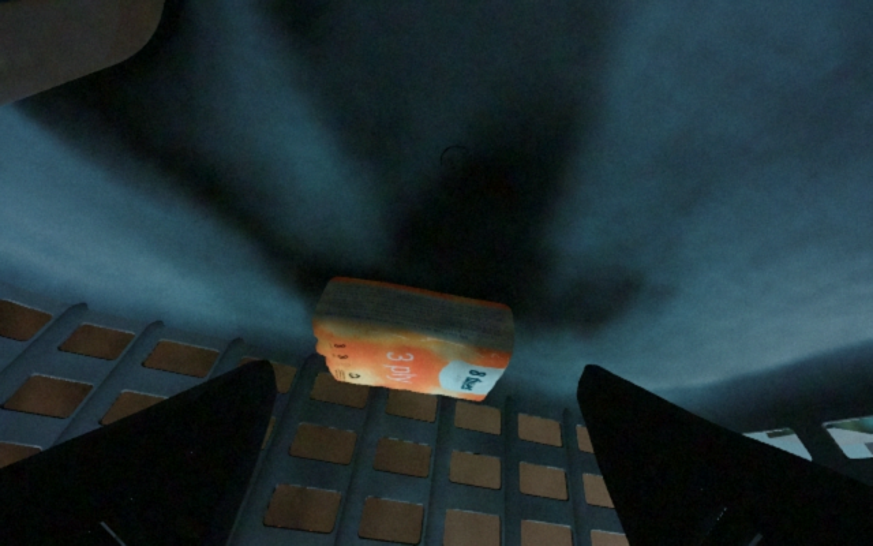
How much does the wrist need to advance for the fingertips to be even with the spot at pixel (737, 403)? Use centimeters.
Answer:
3.0
how far till the fingertips are even with the orange tissue pack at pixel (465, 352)
Use centimeters.
Answer:
0.9
How far left or right of the fingertips is the orange tissue pack? Use centimeters.
Answer:
right: 1.1
how much do i slide the jaws over and up or down so they're lined up on the spot at pixel (734, 427)
Use centimeters.
Answer:
right: 15.1, then down: 6.2
